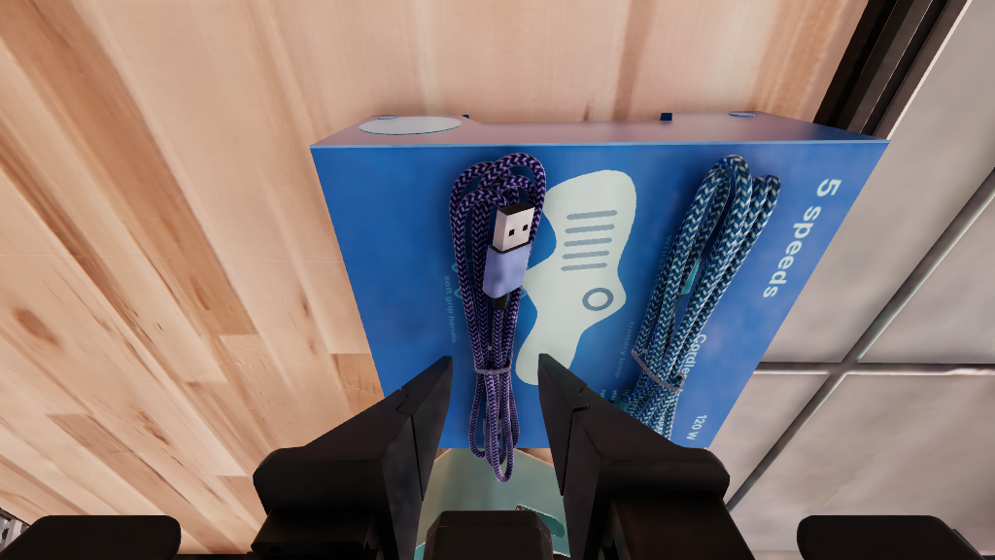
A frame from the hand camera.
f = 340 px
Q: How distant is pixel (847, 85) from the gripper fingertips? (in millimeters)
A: about 196 millimeters
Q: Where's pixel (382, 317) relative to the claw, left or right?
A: left
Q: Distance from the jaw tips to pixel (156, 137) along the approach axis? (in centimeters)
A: about 6.4 centimeters
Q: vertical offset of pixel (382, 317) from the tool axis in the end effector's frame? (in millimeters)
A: 17 millimeters up
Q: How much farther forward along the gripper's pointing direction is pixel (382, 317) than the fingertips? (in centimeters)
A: about 0.7 centimeters
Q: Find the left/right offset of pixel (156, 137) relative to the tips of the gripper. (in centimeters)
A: 16.6 centimeters left
